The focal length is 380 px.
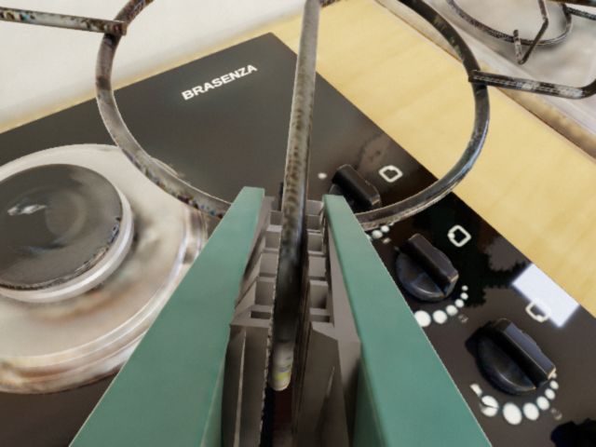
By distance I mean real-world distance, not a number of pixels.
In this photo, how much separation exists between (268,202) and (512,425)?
182 millimetres

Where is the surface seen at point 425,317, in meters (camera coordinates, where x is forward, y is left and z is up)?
(0.202, -0.067, -0.050)

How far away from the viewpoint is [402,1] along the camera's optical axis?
0.163 m

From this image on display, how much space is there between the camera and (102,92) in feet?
0.381

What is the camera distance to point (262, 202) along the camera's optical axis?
6.8 centimetres

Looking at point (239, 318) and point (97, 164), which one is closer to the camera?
point (239, 318)

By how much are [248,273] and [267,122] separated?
0.232 metres

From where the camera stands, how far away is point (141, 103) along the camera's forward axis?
25.9 cm

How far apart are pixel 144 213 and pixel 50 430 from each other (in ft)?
0.336

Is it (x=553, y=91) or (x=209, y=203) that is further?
(x=553, y=91)

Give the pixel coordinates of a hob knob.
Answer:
(419, 278)

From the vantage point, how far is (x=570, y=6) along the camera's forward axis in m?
0.396

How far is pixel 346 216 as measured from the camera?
0.063 metres

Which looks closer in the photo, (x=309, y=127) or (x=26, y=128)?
(x=309, y=127)

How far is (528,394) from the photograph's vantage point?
7.35 inches

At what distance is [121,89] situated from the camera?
263 mm

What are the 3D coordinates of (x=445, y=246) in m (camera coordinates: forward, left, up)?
(0.225, -0.087, -0.014)

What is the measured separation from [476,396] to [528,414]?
0.025 m

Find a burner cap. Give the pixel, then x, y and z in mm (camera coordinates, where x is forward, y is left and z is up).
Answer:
[34, 206], at (171, 118, 8)
